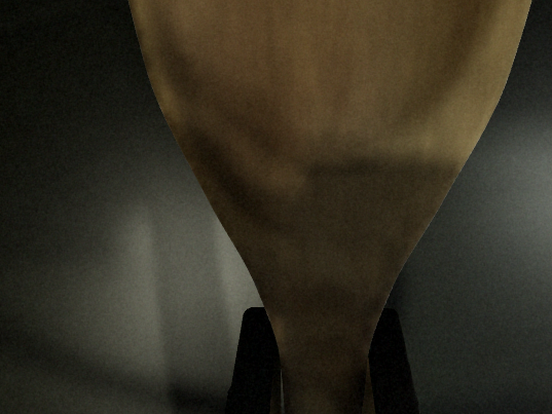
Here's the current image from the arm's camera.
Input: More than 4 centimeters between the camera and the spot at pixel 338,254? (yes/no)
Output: yes
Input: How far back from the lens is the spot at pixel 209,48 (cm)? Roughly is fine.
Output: ~7 centimeters
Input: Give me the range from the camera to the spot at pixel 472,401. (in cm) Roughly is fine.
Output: ~18 centimeters
